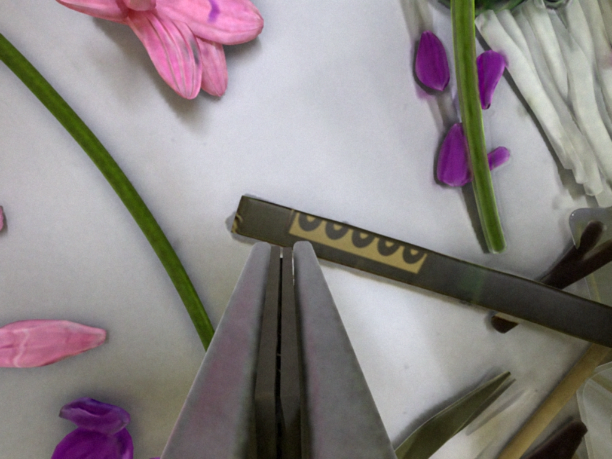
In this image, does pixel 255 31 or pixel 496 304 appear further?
pixel 496 304

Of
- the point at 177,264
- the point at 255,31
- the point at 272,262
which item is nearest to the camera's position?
the point at 272,262

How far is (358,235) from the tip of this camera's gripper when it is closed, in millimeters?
95

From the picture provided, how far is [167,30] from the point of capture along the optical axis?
0.413ft

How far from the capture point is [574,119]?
17.4cm

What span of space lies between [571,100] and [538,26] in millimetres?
37

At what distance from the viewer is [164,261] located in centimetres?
16.5

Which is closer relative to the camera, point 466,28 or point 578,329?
point 466,28

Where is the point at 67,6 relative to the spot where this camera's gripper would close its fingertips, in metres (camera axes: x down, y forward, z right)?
(-0.075, 0.012, -0.058)

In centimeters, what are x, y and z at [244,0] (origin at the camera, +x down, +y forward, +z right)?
(-8.7, 14.3, -2.3)

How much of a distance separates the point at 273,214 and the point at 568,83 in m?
0.15

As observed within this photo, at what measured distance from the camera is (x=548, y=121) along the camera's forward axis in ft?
0.58

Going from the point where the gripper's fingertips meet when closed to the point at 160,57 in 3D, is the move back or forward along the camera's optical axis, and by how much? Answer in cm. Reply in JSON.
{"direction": "forward", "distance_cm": 3.2}

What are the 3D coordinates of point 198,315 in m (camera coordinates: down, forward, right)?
(0.039, 0.171, -0.049)

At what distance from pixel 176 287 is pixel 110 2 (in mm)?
109

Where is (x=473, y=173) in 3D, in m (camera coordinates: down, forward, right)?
(-0.025, 0.171, 0.076)

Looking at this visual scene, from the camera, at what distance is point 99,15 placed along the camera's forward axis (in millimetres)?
107

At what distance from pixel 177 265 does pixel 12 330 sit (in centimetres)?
7.7

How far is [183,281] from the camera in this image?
6.59 inches

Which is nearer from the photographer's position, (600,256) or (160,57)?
(160,57)

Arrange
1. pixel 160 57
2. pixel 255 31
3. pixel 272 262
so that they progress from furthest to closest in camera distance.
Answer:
pixel 255 31
pixel 160 57
pixel 272 262

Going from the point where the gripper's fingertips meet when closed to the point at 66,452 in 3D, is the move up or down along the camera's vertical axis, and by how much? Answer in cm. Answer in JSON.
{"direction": "down", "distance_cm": 8.0}

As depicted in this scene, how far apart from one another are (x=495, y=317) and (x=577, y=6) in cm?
14.3

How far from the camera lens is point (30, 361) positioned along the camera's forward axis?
0.17m

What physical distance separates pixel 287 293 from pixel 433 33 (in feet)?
0.49

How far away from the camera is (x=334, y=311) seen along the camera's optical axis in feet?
0.18

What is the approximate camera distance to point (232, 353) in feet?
0.14
